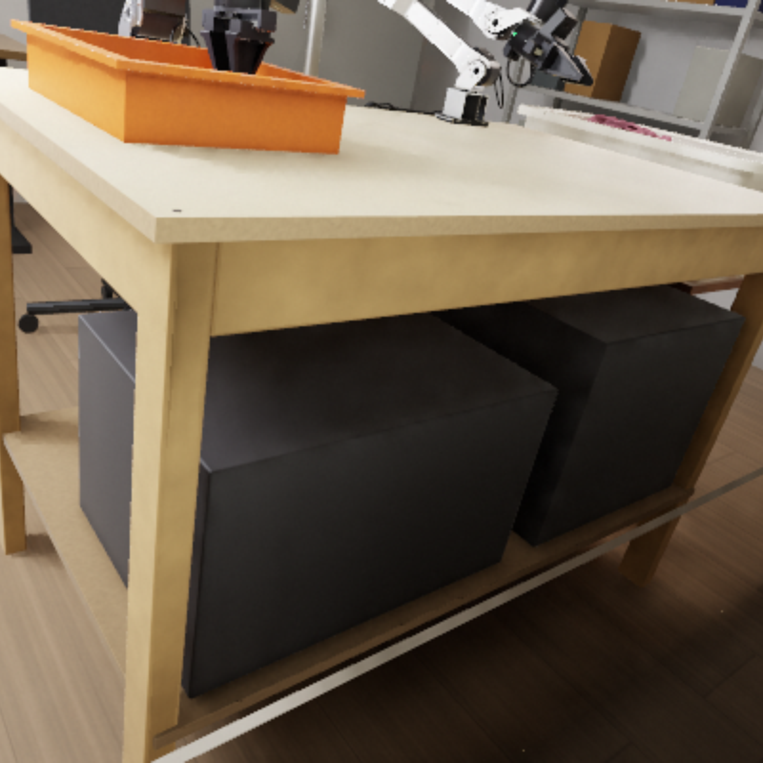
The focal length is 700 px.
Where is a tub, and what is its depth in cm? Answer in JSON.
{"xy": [180, 109], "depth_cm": 71.1}
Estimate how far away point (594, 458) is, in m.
1.168
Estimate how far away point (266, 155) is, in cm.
76.7
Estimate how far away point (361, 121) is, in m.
1.220
